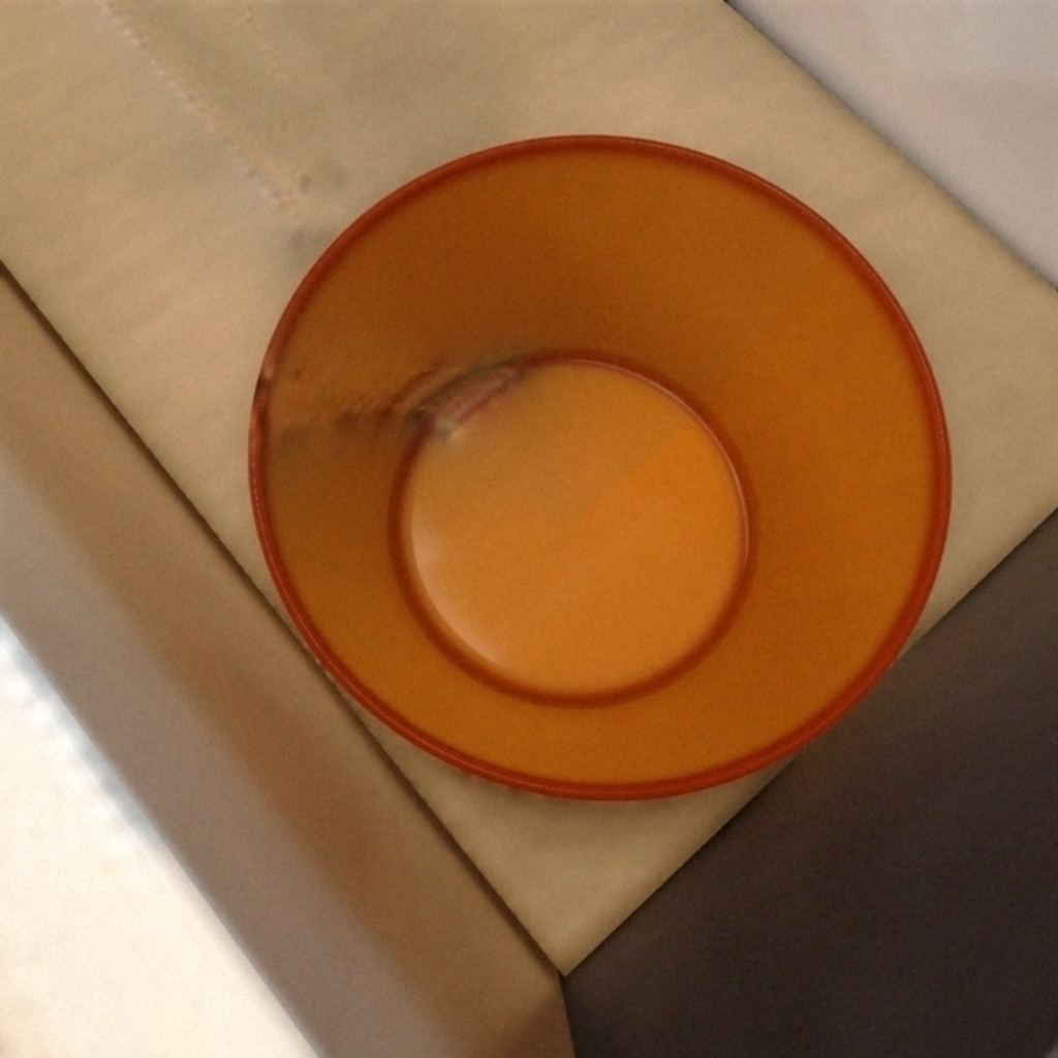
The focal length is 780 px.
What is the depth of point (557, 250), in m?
0.114
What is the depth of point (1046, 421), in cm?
13.8
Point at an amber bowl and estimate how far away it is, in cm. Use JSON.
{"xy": [526, 552], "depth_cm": 12.6}
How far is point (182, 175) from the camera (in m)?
0.143
